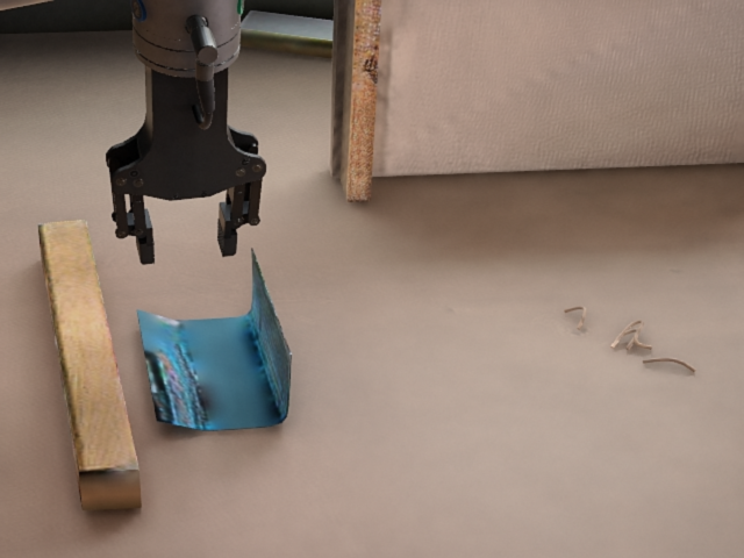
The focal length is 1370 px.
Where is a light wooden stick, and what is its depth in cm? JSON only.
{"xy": [91, 400], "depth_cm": 78.8}
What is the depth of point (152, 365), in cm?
84.9
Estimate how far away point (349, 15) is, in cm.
98.8
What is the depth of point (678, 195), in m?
1.08
